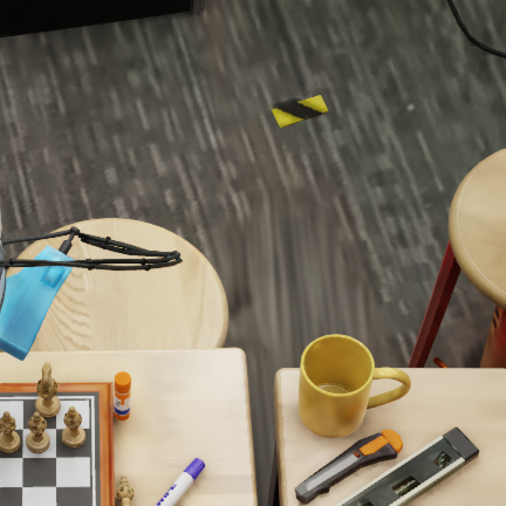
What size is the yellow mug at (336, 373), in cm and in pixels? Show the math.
Physical span ≈ 10.7 cm
Edge pixels: (314, 341), (365, 413)
Span in pixels = sqrt((365 - 314)^2 + (413 - 341)^2) = 88 px
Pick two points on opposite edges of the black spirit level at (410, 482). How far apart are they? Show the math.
Physical span ≈ 4.5 cm
Edge pixels: (398, 463), (419, 496)
Span in pixels = sqrt((419 - 398)^2 + (496 - 463)^2) = 39 px
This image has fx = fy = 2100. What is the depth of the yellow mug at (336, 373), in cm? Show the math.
Depth = focal length * physical span / span in pixels = 2100 * 10.7 / 88 = 255.3 cm
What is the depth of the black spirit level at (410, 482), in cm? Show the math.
Depth = focal length * physical span / span in pixels = 2100 * 4.5 / 39 = 242.3 cm
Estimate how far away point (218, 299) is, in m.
3.017
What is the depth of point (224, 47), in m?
4.189
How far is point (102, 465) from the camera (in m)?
2.476
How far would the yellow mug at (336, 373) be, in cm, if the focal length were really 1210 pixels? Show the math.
Depth = focal length * physical span / span in pixels = 1210 * 10.7 / 88 = 147.1 cm
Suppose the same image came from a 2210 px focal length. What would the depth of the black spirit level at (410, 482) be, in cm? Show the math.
Depth = focal length * physical span / span in pixels = 2210 * 4.5 / 39 = 255.0 cm
